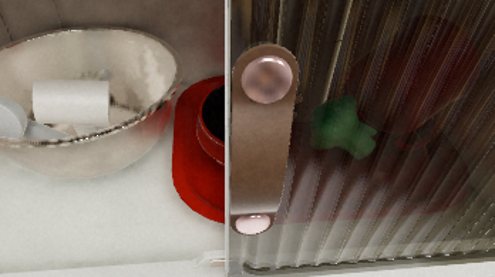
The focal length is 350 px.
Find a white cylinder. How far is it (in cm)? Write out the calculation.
Pixel: (77, 101)
Endpoints: (71, 79), (71, 124)
Span in the image = 124 - 79 = 45 px
Actual span: about 3.3 cm
Depth = focal length * actual span / span in the image = 350 * 3.3 / 45 = 25.7 cm
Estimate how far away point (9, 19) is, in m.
0.35
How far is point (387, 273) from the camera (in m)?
0.22
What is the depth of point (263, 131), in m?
0.12
